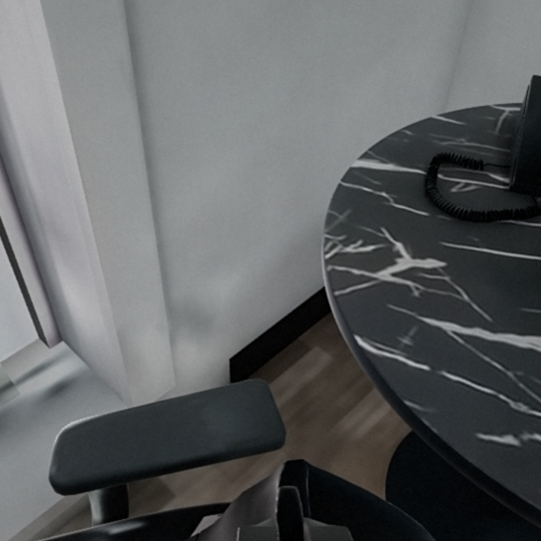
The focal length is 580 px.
Q1. Would the black phone cord at column 441, row 204 be more than 60 centimetres from the camera in this shot?
1) Yes
2) No
A1. 1) Yes

Q2. Distance of point column 389, row 476 from the lens?
1) 126 centimetres
2) 43 centimetres
3) 73 centimetres
4) 25 centimetres
A2. 1) 126 centimetres

Q3. how much further is point column 343, row 428 than point column 253, row 432 from the cam
1) 74 centimetres
2) 228 centimetres
3) 400 centimetres
4) 130 centimetres
A3. 1) 74 centimetres

